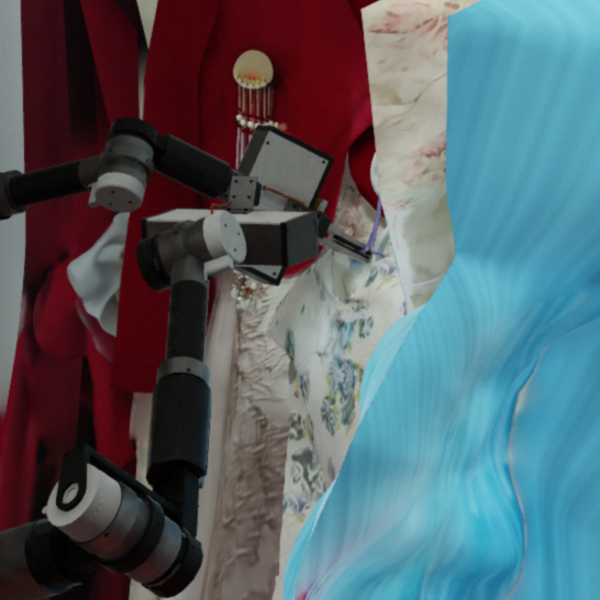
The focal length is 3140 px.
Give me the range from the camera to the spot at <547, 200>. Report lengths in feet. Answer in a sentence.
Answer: The depth of the spot at <547, 200> is 9.4 ft.
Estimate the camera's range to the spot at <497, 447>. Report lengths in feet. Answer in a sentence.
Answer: The z-distance from the camera to the spot at <497, 447> is 10.0 ft.
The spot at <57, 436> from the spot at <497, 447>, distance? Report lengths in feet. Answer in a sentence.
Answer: The Euclidean distance from the spot at <57, 436> to the spot at <497, 447> measures 5.4 ft.
